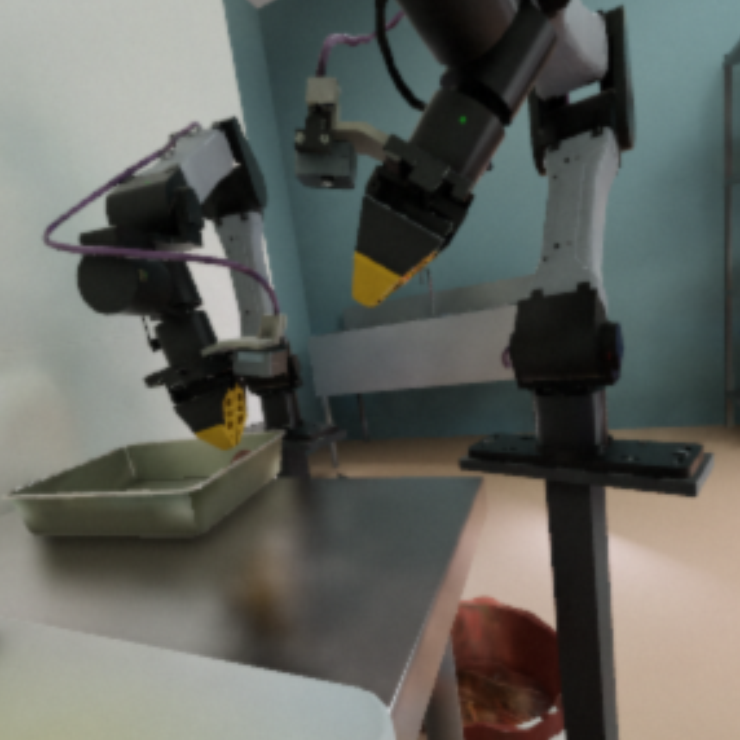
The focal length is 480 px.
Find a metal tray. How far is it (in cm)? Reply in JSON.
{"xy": [182, 500], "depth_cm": 43.6}
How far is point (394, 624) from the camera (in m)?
0.281
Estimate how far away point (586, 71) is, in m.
0.457
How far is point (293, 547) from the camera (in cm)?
40.3
